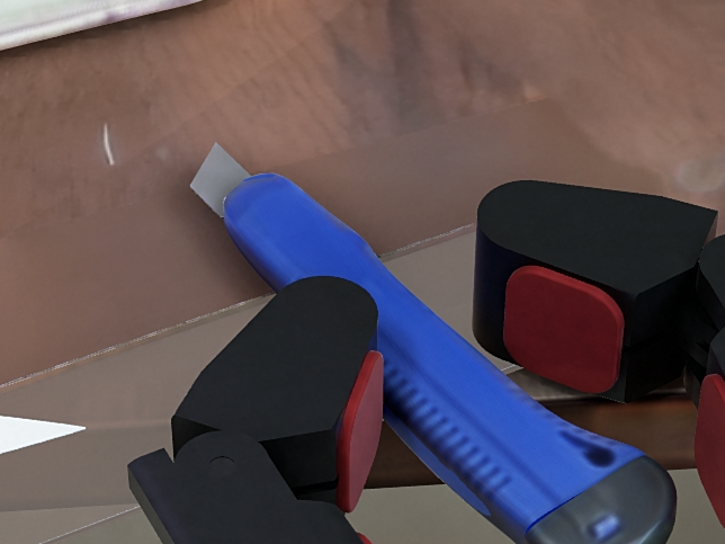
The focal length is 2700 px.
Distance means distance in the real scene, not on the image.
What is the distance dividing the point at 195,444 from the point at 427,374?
7.6cm

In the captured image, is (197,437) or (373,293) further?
(373,293)

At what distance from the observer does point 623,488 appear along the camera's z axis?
62.0 centimetres

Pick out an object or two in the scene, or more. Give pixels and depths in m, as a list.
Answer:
- white triangle (0, 430): 0.642 m
- blue craft knife (488, 422): 0.633 m

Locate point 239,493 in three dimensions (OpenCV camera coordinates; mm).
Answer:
(-26, 48, 579)

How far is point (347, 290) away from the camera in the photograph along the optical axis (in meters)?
0.62

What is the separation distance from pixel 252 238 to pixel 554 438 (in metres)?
0.10

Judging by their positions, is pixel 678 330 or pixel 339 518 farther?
pixel 678 330

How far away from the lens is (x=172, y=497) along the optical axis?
0.58 meters

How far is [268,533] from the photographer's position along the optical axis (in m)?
0.57

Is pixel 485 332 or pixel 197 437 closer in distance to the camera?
pixel 197 437

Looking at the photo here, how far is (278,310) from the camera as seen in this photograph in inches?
24.42

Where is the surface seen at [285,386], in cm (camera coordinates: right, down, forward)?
(-1.7, 2.6, 60.3)

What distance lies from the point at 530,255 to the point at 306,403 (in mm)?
70

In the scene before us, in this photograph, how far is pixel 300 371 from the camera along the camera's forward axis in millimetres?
607

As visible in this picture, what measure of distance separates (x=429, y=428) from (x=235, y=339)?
0.05 m

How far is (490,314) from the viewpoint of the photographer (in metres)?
0.65

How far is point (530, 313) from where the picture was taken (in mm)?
642
